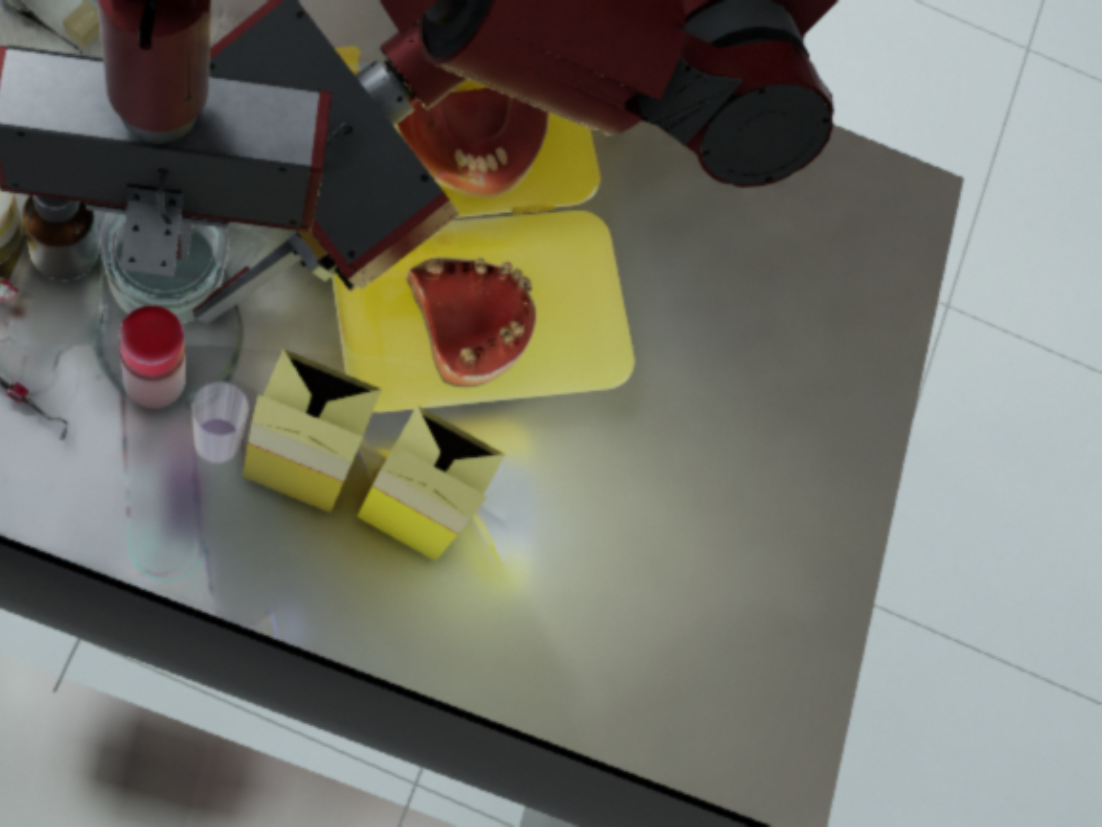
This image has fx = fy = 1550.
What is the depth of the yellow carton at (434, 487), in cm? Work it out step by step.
True span ≈ 5.2 cm
Edges: (386, 460), (476, 510)
Span in pixels = √((476 − 386)² + (510 − 460)²) = 103 px
Distance = focal length × true span / span in pixels = 1550 × 5.2 / 103 = 78.3 cm
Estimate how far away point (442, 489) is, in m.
0.782
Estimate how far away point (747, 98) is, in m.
0.713
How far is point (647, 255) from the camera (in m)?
0.976
